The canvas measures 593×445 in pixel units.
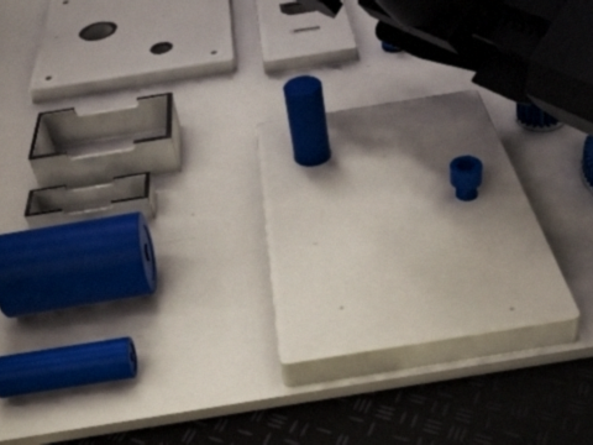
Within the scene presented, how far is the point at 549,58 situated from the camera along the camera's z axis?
1.004 feet

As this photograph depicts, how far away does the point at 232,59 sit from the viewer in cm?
49.1

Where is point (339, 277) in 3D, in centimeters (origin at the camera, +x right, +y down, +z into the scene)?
(1.6, 2.1, 34.6)

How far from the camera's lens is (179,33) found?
1.702 feet

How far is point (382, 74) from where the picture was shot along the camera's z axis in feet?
1.562

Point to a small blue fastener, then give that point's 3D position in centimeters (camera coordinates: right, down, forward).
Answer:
(461,171), at (6.5, -2.0, 36.1)

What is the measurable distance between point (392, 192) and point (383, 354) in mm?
86

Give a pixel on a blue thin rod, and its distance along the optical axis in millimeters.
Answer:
[43,367], 330 millimeters

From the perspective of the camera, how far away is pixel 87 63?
19.92 inches

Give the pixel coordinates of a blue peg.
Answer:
[315,131]

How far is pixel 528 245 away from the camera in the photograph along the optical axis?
1.134 ft

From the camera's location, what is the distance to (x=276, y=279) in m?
0.349

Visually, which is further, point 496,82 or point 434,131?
point 434,131

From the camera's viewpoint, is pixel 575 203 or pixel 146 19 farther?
pixel 146 19

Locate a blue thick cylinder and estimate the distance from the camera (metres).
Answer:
[47, 284], 0.351 metres

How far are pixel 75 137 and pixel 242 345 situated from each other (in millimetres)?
170

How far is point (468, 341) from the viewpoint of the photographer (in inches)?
12.52

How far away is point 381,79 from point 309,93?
0.103m

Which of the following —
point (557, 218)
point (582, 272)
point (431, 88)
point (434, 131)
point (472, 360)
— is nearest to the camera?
point (472, 360)

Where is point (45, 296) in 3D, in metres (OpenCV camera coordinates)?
(-0.096, 0.028, 0.353)

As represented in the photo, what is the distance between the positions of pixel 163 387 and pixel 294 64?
0.215 meters
